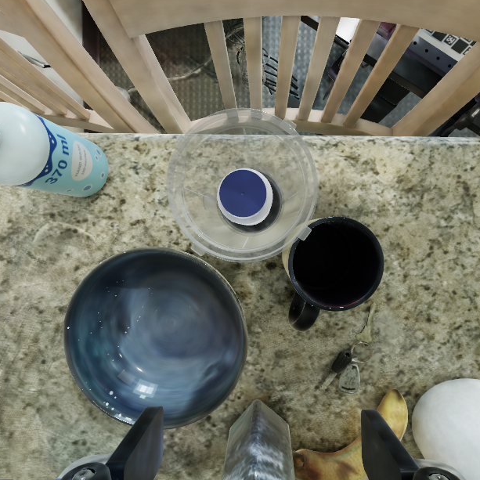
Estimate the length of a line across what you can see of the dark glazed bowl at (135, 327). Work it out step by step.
Actual size ≈ 18.8 cm
Opposite edges: (63, 328), (248, 346)
Size in pixels = sqrt((248 - 63)^2 + (346 - 328)^2) = 186 px
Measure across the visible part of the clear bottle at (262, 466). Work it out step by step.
Actual size ≈ 7.1 cm
Opposite edges: (223, 466), (293, 466)
Size in pixels = 293 - 223 = 70 px
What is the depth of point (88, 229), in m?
0.357
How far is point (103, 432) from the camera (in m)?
0.368
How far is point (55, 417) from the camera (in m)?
0.368
